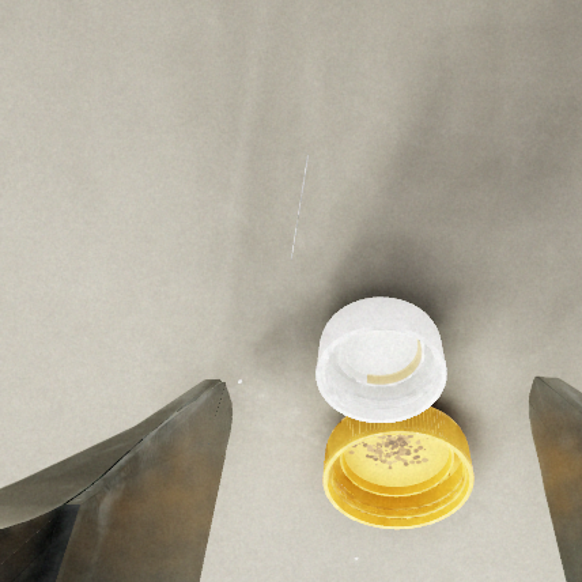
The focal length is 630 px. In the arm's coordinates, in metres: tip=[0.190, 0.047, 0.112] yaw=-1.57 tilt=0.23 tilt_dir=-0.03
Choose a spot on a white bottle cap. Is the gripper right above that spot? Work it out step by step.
White bottle cap: at (403, 367)
Spot straight below the gripper: (378, 335)
Offset right in the image ≈ 0.006 m
Offset up in the image ≈ -0.010 m
Image right, in the arm's axes = (cos(yaw), sin(yaw)) = (cos(-1.57), sin(-1.57)) = (0.001, -1.000)
Image up, in the arm's axes = (-sin(yaw), cos(yaw)) = (1.000, 0.001)
Move = offset right × image right + offset up × image up = 0.006 × (0.001, -1.000) + (-0.010) × (1.000, 0.001) = (-0.010, -0.006) m
New position = tip + move = (0.190, 0.047) + (-0.010, -0.006) = (0.180, 0.041) m
Length of the move = √((-0.010)² + (-0.006)²) = 0.012 m
Lined up (within 0.02 m)? 0.012 < 0.02, so yes
